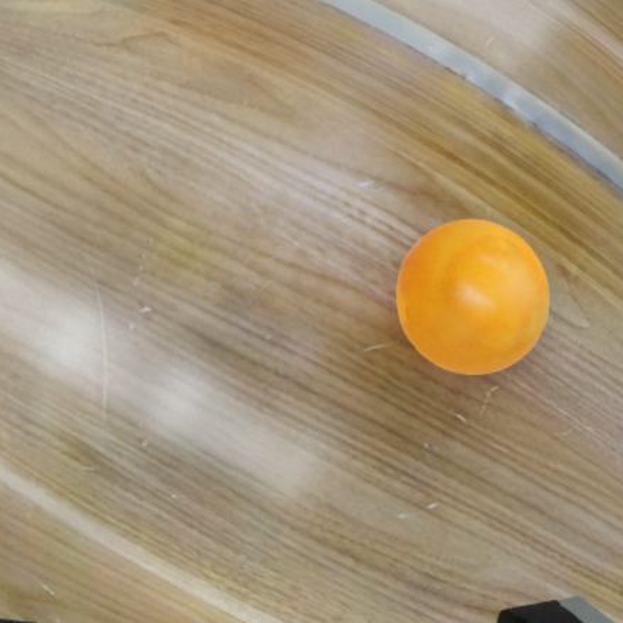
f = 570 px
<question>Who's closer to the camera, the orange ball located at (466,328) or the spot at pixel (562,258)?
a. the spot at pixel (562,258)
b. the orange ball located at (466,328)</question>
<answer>b. the orange ball located at (466,328)</answer>
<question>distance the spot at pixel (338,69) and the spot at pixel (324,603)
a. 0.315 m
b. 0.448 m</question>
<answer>a. 0.315 m</answer>
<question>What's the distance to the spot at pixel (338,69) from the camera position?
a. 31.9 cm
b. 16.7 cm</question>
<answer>a. 31.9 cm</answer>
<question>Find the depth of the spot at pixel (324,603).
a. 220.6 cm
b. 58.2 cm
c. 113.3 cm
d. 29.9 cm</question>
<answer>d. 29.9 cm</answer>
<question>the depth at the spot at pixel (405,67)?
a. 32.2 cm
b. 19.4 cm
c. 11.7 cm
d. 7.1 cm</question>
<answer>a. 32.2 cm</answer>
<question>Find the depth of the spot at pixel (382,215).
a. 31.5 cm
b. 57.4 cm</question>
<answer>a. 31.5 cm</answer>
